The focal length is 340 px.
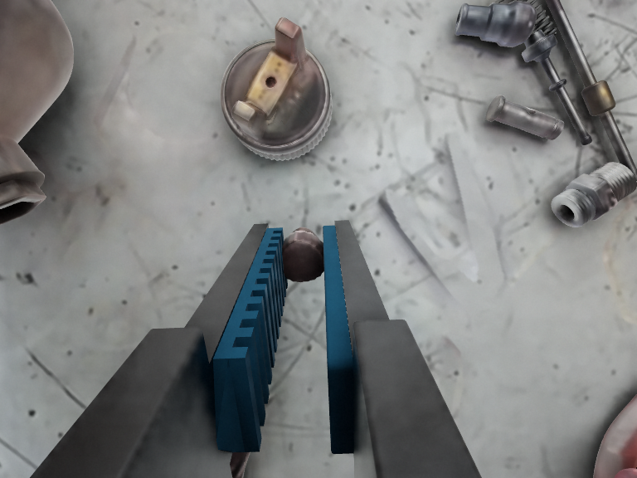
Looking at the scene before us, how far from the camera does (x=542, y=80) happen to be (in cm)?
12.5

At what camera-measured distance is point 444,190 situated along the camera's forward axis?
128mm

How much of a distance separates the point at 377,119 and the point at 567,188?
7.2 centimetres

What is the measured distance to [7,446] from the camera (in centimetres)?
13.7

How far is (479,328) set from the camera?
13.2 centimetres

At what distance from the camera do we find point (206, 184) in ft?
0.422

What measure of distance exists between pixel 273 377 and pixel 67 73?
12.7 centimetres

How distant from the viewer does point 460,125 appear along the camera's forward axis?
12.6 cm

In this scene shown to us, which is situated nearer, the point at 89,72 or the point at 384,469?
the point at 384,469

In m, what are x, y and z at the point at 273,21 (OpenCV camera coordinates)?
(-0.016, -0.079, 0.124)

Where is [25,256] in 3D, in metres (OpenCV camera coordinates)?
(-0.113, 0.007, 0.131)

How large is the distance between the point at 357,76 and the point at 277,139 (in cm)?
4.2

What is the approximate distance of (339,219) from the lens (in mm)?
129

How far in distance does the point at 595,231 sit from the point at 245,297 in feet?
0.454

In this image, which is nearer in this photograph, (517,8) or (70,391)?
(517,8)

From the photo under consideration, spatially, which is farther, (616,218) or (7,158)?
(616,218)

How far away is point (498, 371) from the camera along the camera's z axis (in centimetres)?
13.3

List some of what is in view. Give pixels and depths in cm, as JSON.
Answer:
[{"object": "short silver pin", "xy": [522, 116], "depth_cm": 11.9}, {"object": "dark valve plug", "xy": [488, 21], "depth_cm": 11.4}, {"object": "valve stem", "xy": [537, 40], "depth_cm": 11.7}, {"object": "long fluid needle", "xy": [600, 106], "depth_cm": 11.9}, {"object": "small silver threaded fitting", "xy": [595, 190], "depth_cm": 11.3}]
